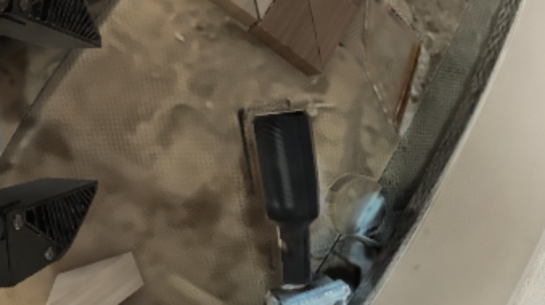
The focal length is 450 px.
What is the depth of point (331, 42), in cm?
26.9
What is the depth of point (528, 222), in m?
0.251
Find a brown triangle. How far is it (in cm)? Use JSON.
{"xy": [280, 36], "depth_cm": 26.0}
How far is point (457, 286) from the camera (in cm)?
23.5
